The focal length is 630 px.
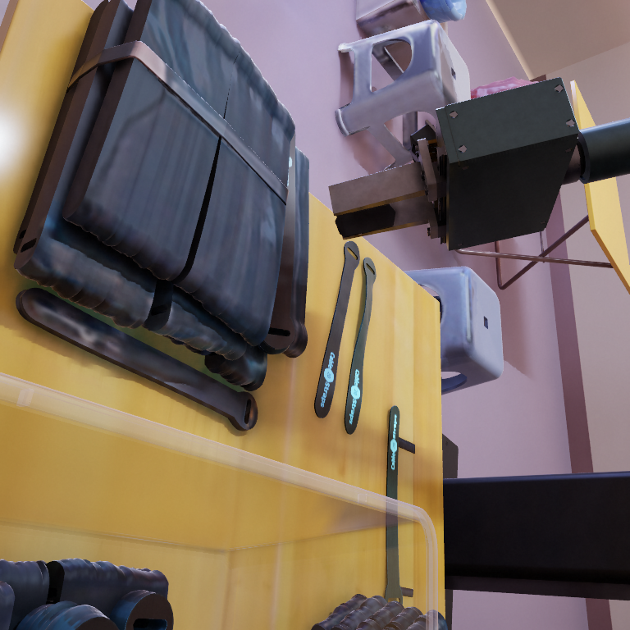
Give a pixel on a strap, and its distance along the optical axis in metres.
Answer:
(394, 492), 0.639 metres

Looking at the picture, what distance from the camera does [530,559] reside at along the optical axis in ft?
2.710

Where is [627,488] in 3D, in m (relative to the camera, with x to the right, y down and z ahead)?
(0.400, 0.222, 0.801)

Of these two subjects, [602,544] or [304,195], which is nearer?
[304,195]

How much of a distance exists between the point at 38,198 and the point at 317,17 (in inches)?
65.02

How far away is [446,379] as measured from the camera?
1763mm

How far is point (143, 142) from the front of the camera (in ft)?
1.185

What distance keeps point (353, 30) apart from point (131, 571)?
6.455 ft

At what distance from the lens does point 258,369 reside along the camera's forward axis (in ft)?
1.540

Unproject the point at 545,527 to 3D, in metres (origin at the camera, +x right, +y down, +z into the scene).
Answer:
(0.307, 0.283, 0.835)

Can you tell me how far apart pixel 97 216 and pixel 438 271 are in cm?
133.9

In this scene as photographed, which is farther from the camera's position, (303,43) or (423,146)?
(303,43)

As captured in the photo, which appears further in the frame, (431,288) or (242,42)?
(431,288)

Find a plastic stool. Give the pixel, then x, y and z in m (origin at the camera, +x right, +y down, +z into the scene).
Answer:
(432,89), at (0.312, -0.600, 1.664)

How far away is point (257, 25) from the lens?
153.2 cm

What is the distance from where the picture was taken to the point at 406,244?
2.003 metres

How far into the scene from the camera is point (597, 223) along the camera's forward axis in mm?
2009

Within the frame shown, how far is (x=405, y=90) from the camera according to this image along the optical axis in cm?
168.3

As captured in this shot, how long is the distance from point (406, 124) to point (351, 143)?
0.936 feet
